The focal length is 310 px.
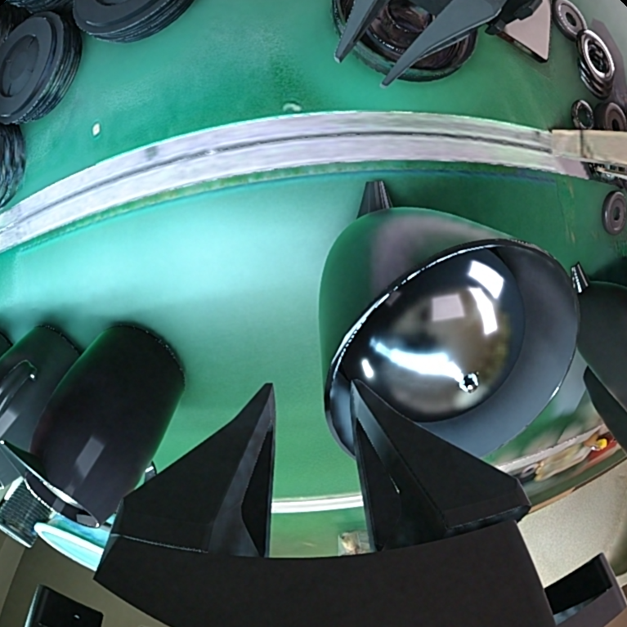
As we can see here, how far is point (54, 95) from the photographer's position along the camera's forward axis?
0.547 ft

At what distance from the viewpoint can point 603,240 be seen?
10.75 inches

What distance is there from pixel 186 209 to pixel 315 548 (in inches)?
30.00

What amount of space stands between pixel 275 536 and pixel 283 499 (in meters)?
0.191

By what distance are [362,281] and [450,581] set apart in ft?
0.321

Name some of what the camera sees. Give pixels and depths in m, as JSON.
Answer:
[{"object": "black jug", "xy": [95, 457], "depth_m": 0.173}]

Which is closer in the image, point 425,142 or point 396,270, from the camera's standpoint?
point 396,270

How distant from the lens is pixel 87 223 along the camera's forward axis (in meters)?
0.250

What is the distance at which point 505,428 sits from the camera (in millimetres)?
144

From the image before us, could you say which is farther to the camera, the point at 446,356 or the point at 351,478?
the point at 351,478

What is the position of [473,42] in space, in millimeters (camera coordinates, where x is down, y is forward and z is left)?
(-234, 163, -137)

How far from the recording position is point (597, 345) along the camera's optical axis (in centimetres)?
23.9

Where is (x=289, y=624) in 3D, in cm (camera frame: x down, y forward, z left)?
(4.2, 2.6, 0.3)

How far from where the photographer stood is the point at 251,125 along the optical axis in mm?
220

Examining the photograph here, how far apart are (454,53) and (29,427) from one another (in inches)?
21.87

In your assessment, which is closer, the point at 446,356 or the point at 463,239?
the point at 463,239

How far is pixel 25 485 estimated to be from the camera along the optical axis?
1.531ft

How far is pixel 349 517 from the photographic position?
0.514m
